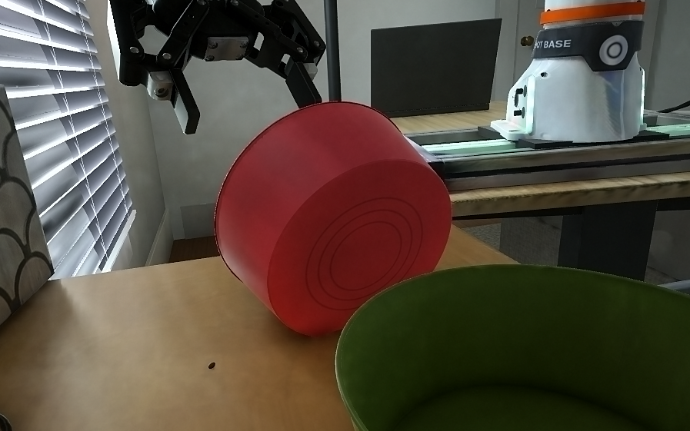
The dark rectangular panel at x=404, y=87 lies at a distance from pixel x=403, y=429 of about one hundred thirty-one centimetres.
The camera is separated from the dark rectangular panel at x=404, y=87 by one hundred thirty-eight centimetres.
The camera is separated from pixel x=403, y=429 by sixteen centimetres.
The distance between the lens and pixel x=416, y=97 is one hundred forty centimetres.
Pixel x=491, y=282 appears at a camera distance of eighteen centimetres.
Pixel x=421, y=312 has a depth from the camera of eighteen centimetres.
Pixel x=444, y=127 and pixel x=618, y=378 differ in depth, and the closer of them is pixel x=618, y=378.
